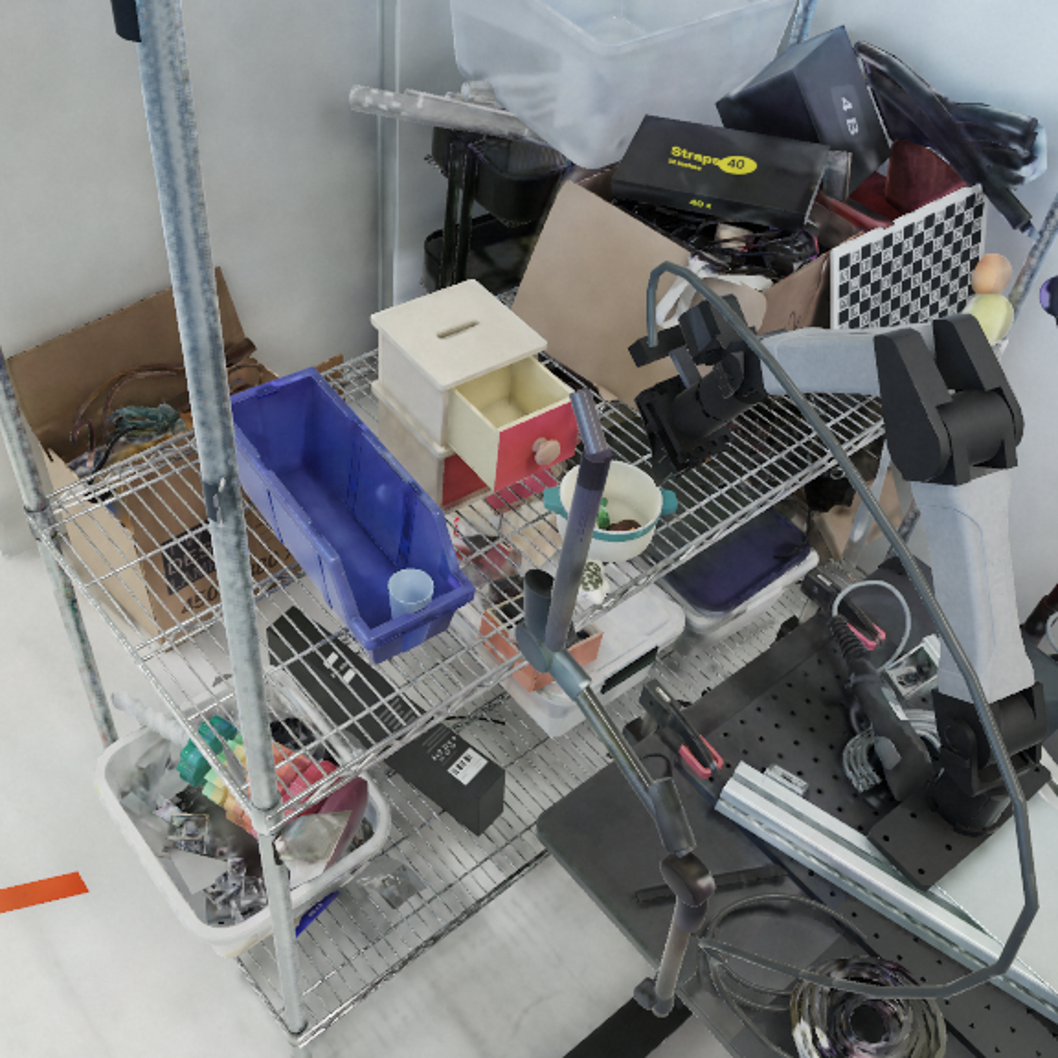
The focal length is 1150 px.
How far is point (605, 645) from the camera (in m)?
1.84
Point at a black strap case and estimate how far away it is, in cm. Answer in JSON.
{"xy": [713, 157], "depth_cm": 157.1}
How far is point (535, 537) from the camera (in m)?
1.87
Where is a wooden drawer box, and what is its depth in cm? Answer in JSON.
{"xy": [489, 399], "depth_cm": 138.2}
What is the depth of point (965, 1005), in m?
1.00
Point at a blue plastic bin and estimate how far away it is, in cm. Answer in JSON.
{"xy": [326, 498], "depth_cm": 143.0}
